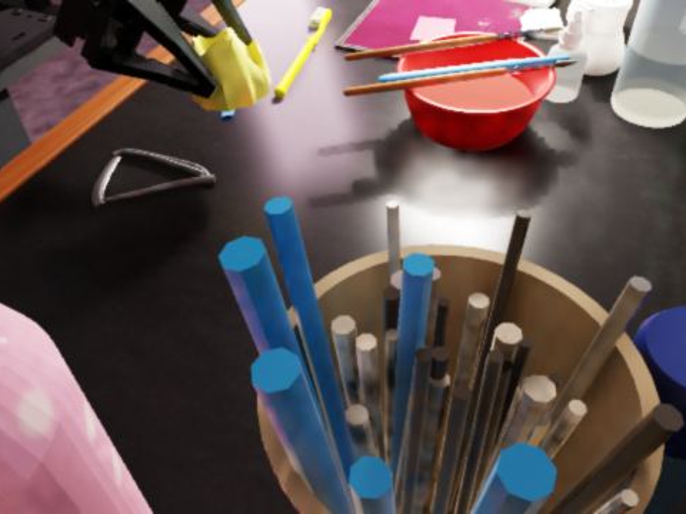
is the large clear liquid bottle at (675, 63) further away than 1000 mm from cam
True or false?
false
Work out how far the blue rod at (272, 380) is from the camera's viewpoint.
132 mm
How far away from the viewer does the spot at pixel (106, 73) sit?
2109 mm
Who's farther from the camera here, the brown handled brush at (412, 47) or the spot at pixel (549, 389)?
the brown handled brush at (412, 47)
Depth to the spot at pixel (635, 124), please.
510 mm
Which is further into the scene, the spot at pixel (450, 114) or the spot at pixel (327, 407)?
the spot at pixel (450, 114)
What's the camera's distance to the spot at pixel (523, 464)?
110 mm
Check: the spot at pixel (552, 42) nearer than 460 mm to camera? True or false?
false
